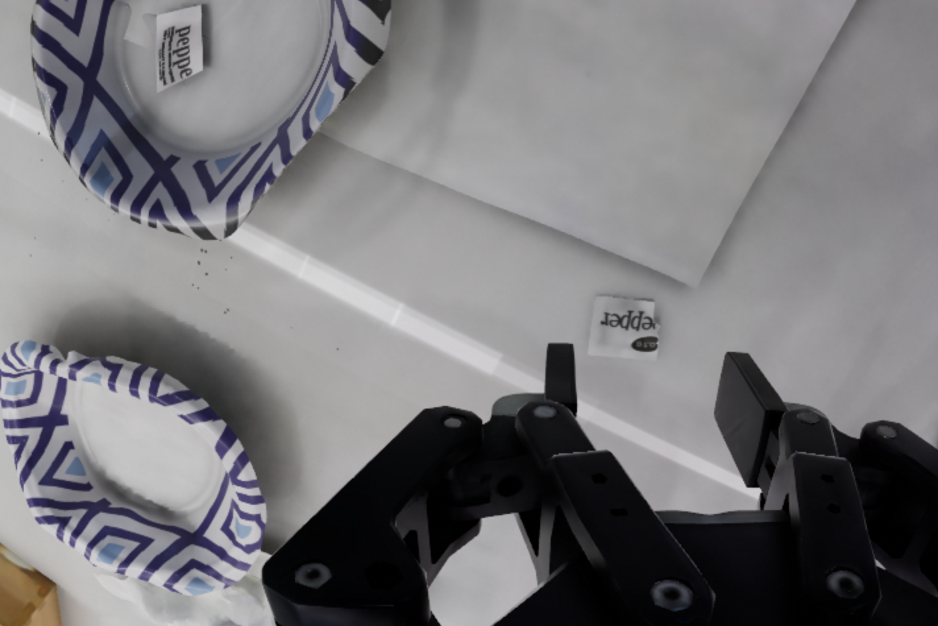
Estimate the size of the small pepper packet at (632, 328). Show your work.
Actual span ≈ 2.6 cm
Opposite edges: (591, 325), (657, 331)
Span in the image = √((657 - 591)² + (331 - 325)²) = 66 px
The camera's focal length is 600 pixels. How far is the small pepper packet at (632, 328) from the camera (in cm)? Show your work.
Distance = focal length × actual span / span in the image = 600 × 2.6 / 66 = 23.6 cm
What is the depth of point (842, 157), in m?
0.21
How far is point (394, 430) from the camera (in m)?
0.26
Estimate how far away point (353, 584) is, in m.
0.07
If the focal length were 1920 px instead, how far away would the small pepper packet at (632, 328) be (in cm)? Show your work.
Distance = focal length × actual span / span in the image = 1920 × 2.6 / 66 = 75.6 cm
